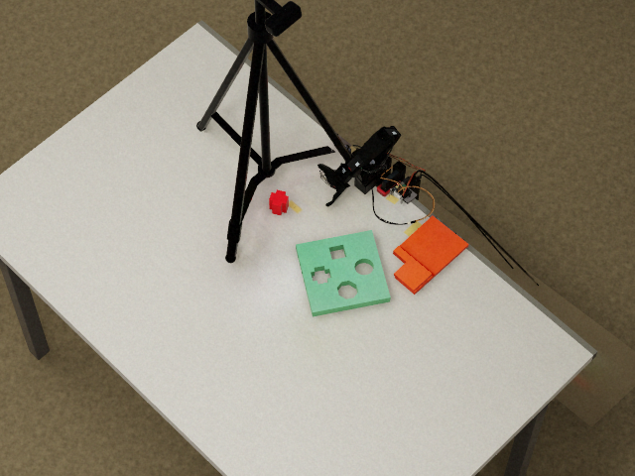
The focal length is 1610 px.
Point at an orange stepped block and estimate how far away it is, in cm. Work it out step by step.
Location: (419, 269)
Endpoints: (409, 237), (440, 271)
Size in the image = √((440 - 409)² + (271 - 237)²) = 46 px
Actual size ≈ 10.6 cm
Distance = focal length · actual size / size in the image = 1610 · 10.6 / 46 = 371.0 cm
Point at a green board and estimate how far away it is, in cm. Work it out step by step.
Location: (368, 291)
Endpoints: (303, 280), (381, 265)
Size in the image = √((381 - 303)² + (280 - 265)²) = 79 px
Actual size ≈ 17.4 cm
Distance = focal length · actual size / size in the image = 1610 · 17.4 / 79 = 354.6 cm
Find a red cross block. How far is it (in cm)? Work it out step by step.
Location: (280, 204)
Endpoints: (278, 190), (278, 215)
Size in the image = 215 - 190 = 25 px
Actual size ≈ 5.6 cm
Distance = focal length · actual size / size in the image = 1610 · 5.6 / 25 = 360.6 cm
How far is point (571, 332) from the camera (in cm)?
345.1
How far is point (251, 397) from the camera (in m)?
3.371
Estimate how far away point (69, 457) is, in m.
4.081
